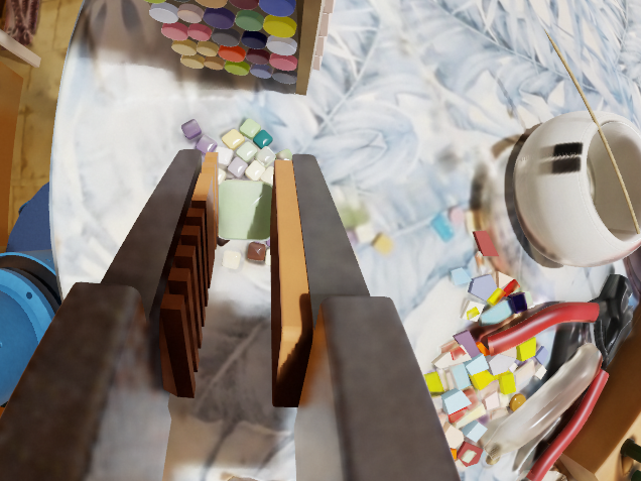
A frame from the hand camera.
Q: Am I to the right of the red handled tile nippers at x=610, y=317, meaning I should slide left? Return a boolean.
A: False
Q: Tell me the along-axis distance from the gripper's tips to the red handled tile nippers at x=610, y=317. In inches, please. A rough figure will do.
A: 4
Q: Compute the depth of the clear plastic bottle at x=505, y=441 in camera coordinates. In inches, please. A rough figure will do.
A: 9
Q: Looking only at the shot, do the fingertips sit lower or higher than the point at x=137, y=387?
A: Higher
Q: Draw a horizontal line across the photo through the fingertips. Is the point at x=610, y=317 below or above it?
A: Below
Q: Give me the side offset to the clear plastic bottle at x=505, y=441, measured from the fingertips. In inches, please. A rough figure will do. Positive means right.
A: +7
